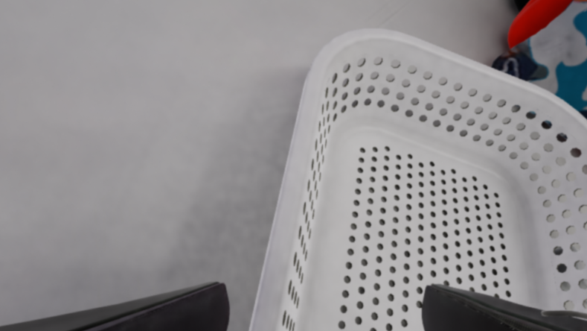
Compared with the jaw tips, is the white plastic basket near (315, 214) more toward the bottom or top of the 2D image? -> Top.
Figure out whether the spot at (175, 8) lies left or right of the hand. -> Left.
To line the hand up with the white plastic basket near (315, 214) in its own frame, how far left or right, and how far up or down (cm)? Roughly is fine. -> 1cm to the left; 9cm down.
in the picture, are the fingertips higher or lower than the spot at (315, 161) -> Lower.
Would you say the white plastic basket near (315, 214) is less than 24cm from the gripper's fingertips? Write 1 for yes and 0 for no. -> 1
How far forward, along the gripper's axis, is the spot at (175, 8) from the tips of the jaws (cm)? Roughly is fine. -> 27cm.
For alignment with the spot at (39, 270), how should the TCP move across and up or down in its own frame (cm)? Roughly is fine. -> 16cm to the left; 8cm down.
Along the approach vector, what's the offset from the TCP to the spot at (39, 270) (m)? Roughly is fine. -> 0.08m.
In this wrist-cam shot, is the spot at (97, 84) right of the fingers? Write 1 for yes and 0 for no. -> 0
